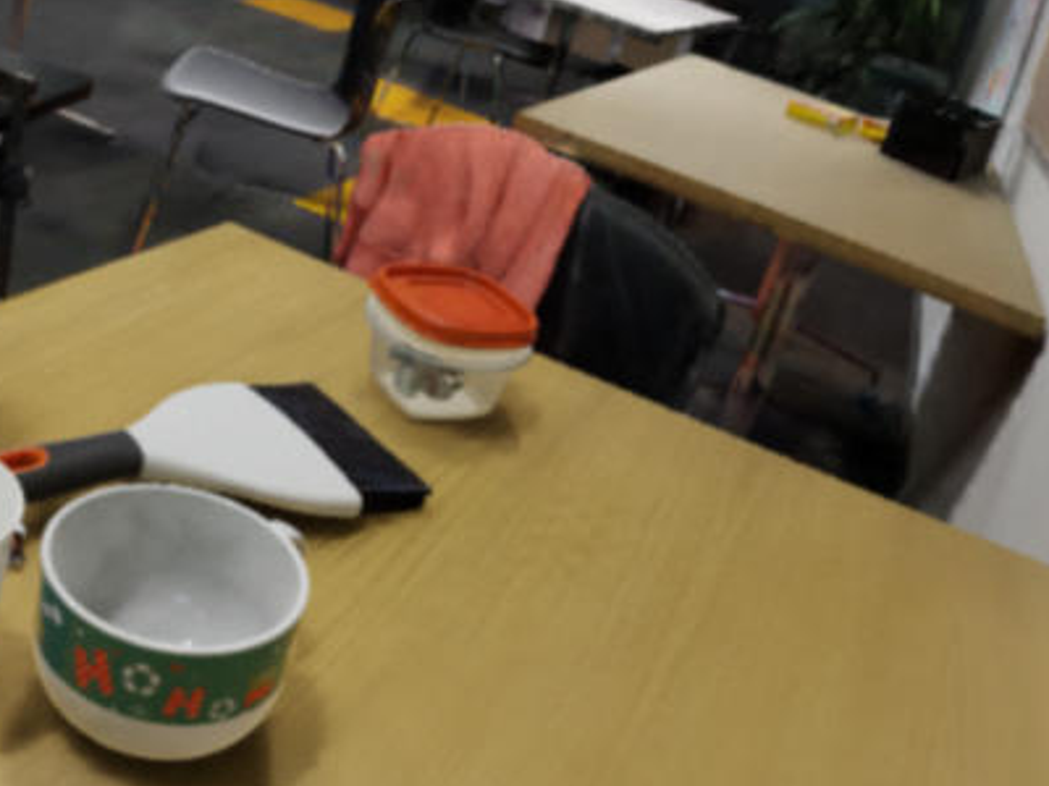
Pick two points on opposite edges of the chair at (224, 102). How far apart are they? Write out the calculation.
Real size ≈ 41.3 cm
Opposite edges: (160, 82), (338, 138)
Size in the image = √((338 - 160)² + (138 - 82)²) = 187 px
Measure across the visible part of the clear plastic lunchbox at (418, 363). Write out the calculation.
Real size ≈ 10.4 cm
Opposite edges: (369, 346), (500, 392)
Size in the image = √((500 - 369)² + (392 - 346)²) = 139 px
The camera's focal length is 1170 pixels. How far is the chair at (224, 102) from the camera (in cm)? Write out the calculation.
Distance from the camera = focal length × real size / size in the image = 1170 × 41.3 / 187 = 258.4 cm
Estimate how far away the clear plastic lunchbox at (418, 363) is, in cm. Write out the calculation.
Distance from the camera = focal length × real size / size in the image = 1170 × 10.4 / 139 = 87.5 cm
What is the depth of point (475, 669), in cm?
60.2
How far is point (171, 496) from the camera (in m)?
0.543
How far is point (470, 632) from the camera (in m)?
0.632
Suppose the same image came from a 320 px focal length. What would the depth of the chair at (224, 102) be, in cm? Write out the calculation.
Distance from the camera = focal length × real size / size in the image = 320 × 41.3 / 187 = 70.7 cm
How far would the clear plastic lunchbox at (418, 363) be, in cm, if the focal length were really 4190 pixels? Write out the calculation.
Distance from the camera = focal length × real size / size in the image = 4190 × 10.4 / 139 = 313.5 cm
